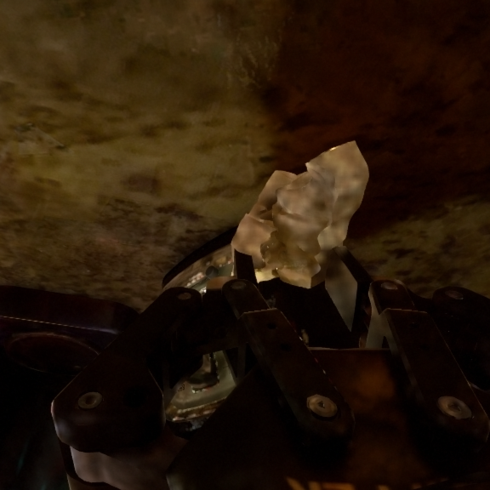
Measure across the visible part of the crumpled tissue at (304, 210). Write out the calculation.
Physical size ≈ 4.3 cm
Edge pixels: (263, 189), (346, 232)
Size in pixels = √((346 − 263)² + (232 − 189)²) = 93 px
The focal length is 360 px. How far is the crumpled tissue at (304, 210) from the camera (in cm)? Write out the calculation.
Depth = focal length × physical size ÷ size in pixels = 360 × 4.3 ÷ 93 = 16.6 cm
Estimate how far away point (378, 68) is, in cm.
23.6
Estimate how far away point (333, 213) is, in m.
0.14
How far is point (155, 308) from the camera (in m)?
0.11
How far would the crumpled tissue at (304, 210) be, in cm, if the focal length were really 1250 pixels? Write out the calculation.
Depth = focal length × physical size ÷ size in pixels = 1250 × 4.3 ÷ 93 = 57.8 cm
